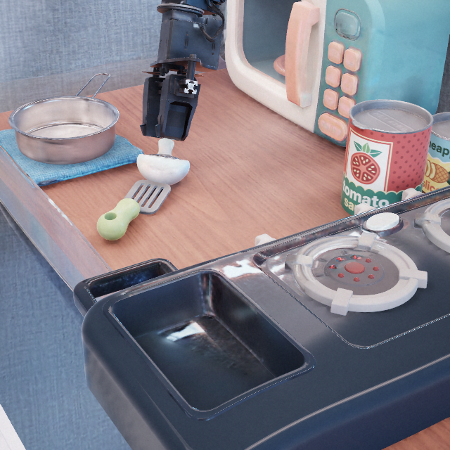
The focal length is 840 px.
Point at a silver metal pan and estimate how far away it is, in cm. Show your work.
Pixel: (45, 130)
Endpoints: (19, 148), (115, 108)
Size in the image = √((115 − 19)² + (148 − 108)²) = 104 px
True size ≈ 9.6 cm
Distance = focal length × true size / size in the image = 840 × 9.6 / 104 = 77.5 cm
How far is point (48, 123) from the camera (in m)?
0.801
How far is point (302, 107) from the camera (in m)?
0.823
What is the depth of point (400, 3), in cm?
72.8
